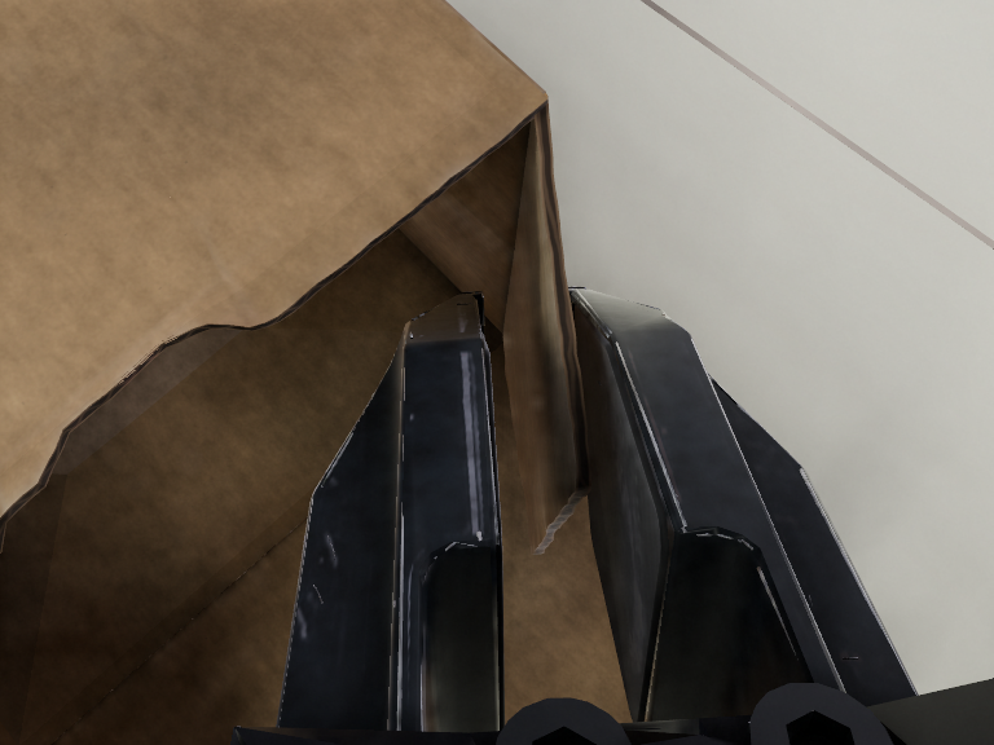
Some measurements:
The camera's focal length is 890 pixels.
Left/right offset of the spot at column 840, row 367 with respect to the end effector in cm? Number only. Use signs: + is right.

5.8

Robot self-check: advance 7 centimetres in gripper direction; still short of the spot at column 748, row 238? Write 1 for yes and 0 for no.

0

is the spot at column 117, row 537 left of the jaws
Write 1 for yes and 0 for no.

1

gripper has to go right for the spot at column 748, row 238? Write 1 for yes and 0 for no.

1

Would the hand remain short of the spot at column 840, row 367 following a 6 centimetres forward move along its axis? Write 1 for yes and 0 for no.

0

